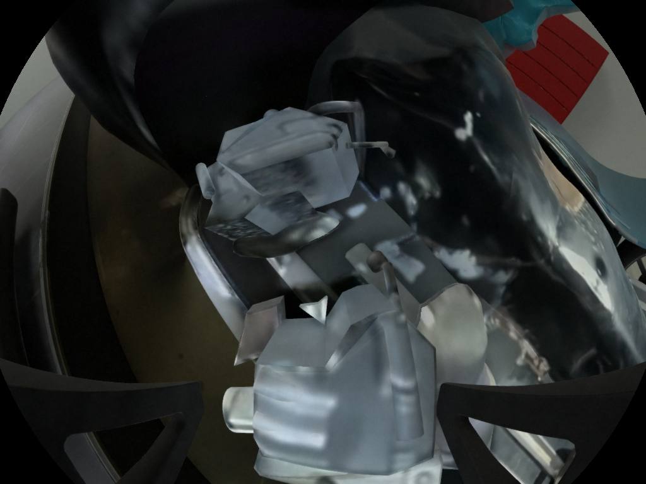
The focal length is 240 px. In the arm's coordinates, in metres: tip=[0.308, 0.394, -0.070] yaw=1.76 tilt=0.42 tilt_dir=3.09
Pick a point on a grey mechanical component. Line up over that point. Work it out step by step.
Grey mechanical component: pixel (284, 170)
Going straight down, the gripper lands at: (315, 400)
Error right in the image: about -0.016 m
Error up in the image: about 0.095 m
Image right, in the arm's axes = (cos(yaw), sin(yaw)) = (cos(1.76), sin(1.76)) = (-0.188, 0.982)
Image up, in the arm's axes = (-sin(yaw), cos(yaw)) = (-0.982, -0.188)
Move = error right * image right + error up * image up = -0.016 * (-0.188, 0.982) + 0.095 * (-0.982, -0.188) = (-0.090, -0.034) m
Target = tip + move = (0.308, 0.394) + (-0.090, -0.034) = (0.218, 0.360) m
Distance to move = sqrt((-0.090)^2 + (-0.034)^2) = 0.096 m
Lined up before moving (within 0.02 m)? 0.096 >= 0.02, so no
